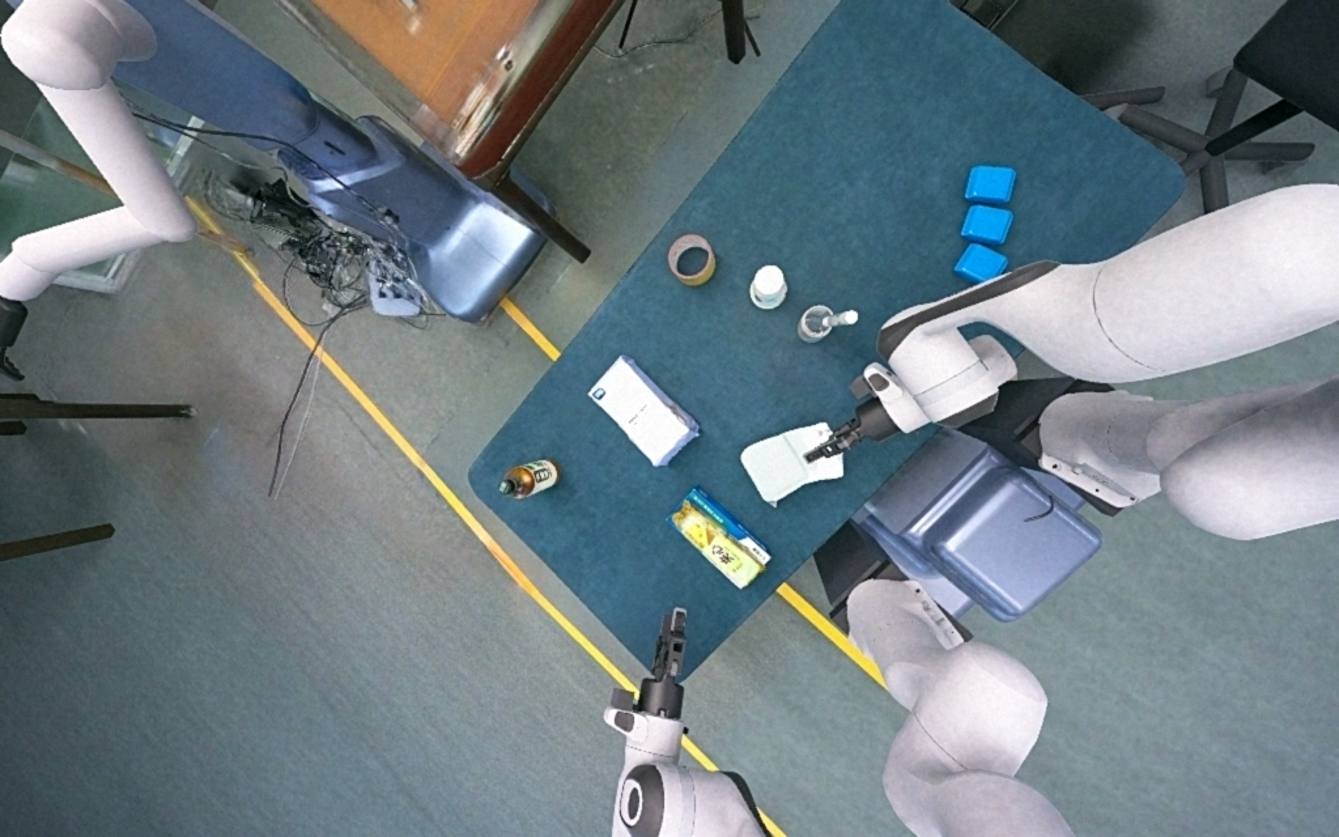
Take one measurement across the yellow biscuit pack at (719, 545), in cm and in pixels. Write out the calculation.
True size ~ 19.7 cm
Edge pixels: (679, 510), (755, 577)
Size in the image = sqrt((755 - 679)**2 + (577 - 510)**2) = 101 px
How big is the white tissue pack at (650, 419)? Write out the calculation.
True size ~ 22.2 cm
Edge pixels: (605, 374), (681, 449)
Size in the image = sqrt((681 - 605)**2 + (449 - 374)**2) = 107 px
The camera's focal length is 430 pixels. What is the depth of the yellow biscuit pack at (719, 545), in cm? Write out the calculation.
Distance from the camera = focal length * true size / size in the image = 430 * 19.7 / 101 = 83.9 cm
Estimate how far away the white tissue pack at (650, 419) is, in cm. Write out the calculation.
Distance from the camera = focal length * true size / size in the image = 430 * 22.2 / 107 = 89.2 cm
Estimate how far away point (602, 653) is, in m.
1.831
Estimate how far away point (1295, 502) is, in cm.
41.4
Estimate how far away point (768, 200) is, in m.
0.894
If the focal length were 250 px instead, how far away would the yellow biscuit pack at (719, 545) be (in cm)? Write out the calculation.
Distance from the camera = focal length * true size / size in the image = 250 * 19.7 / 101 = 48.8 cm
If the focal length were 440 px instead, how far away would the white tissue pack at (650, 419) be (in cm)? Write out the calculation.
Distance from the camera = focal length * true size / size in the image = 440 * 22.2 / 107 = 91.3 cm
